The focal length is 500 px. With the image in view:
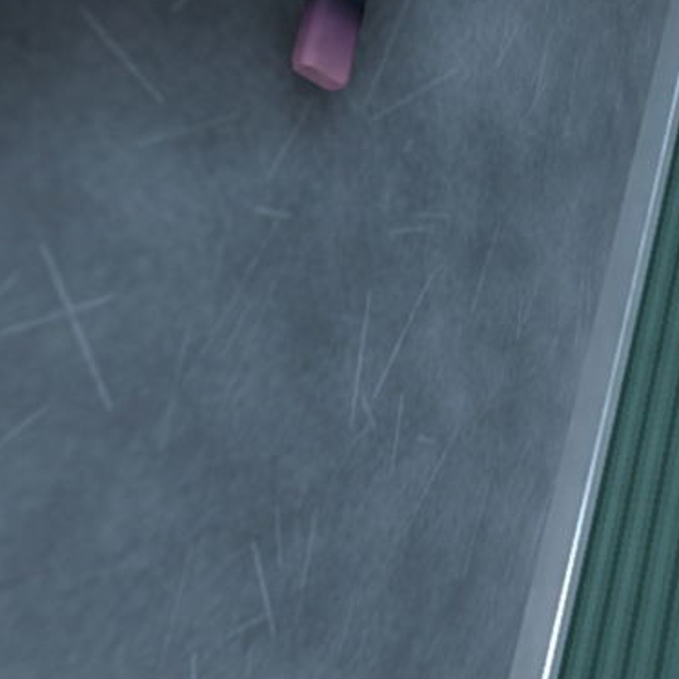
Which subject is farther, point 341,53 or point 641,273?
point 641,273

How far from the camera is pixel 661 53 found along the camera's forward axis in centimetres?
38.6

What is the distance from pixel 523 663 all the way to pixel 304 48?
414 mm

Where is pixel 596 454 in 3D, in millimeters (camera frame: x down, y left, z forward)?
(81, -191, 369)

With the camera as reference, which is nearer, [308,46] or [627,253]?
[308,46]

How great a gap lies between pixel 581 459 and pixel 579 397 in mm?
45

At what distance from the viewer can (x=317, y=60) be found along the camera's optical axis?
0.157 metres

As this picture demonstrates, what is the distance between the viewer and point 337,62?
16.2cm

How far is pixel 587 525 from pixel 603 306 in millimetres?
164

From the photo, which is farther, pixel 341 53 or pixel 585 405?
pixel 585 405

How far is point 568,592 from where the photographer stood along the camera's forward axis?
1.220ft

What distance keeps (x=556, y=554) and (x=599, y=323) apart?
0.568 ft

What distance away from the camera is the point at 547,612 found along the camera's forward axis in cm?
37.4

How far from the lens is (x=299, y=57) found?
15.7cm

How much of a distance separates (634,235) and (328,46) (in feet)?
1.080

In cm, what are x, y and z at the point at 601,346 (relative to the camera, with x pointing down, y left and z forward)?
(0.3, -20.7, 37.8)

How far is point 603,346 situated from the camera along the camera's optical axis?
1.238 feet

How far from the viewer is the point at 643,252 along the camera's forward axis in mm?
372

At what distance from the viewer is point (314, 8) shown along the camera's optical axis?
0.507 feet

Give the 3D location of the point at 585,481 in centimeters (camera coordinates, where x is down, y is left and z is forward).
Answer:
(10.0, -18.1, 37.0)

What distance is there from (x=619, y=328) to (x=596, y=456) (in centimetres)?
9.8
